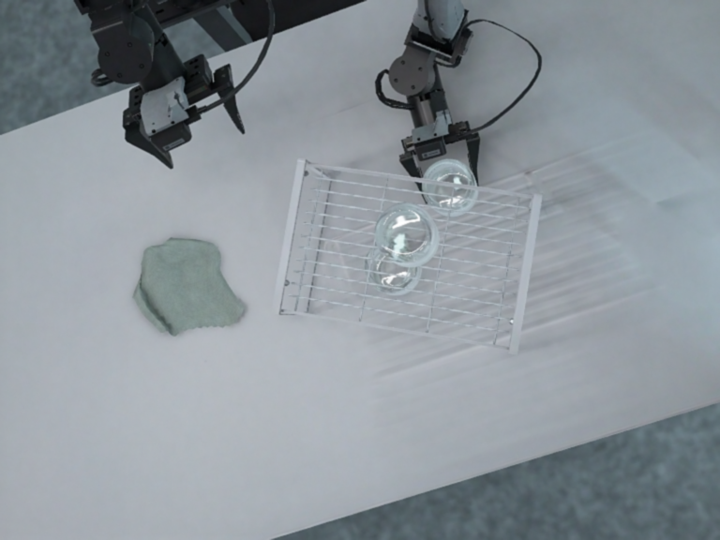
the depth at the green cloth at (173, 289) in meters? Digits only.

1.58

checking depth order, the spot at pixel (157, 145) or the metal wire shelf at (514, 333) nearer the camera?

spot at pixel (157, 145)

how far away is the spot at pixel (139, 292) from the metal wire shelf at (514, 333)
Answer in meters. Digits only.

0.61

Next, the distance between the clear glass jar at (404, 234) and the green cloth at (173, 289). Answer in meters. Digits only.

0.46

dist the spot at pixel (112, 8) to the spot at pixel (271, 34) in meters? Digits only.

0.18

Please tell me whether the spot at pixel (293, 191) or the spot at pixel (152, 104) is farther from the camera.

spot at pixel (293, 191)

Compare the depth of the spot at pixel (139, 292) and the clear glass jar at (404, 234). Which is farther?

spot at pixel (139, 292)

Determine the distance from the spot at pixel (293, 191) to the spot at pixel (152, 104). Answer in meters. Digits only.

0.30

